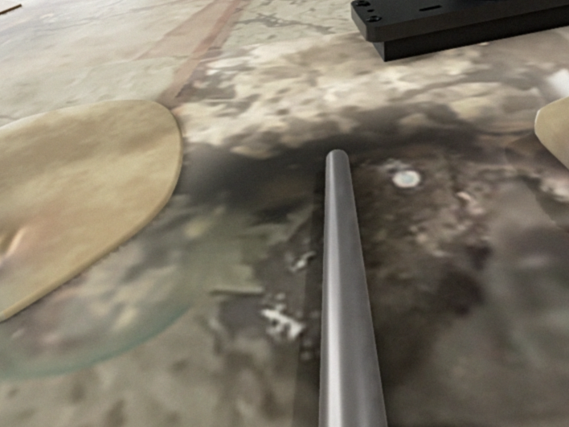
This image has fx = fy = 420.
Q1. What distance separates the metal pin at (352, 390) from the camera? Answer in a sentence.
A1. It's about 104 millimetres away.

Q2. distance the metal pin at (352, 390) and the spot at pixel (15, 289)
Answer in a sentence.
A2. My estimate is 147 millimetres.

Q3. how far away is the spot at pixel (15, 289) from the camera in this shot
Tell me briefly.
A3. 175 millimetres or so.

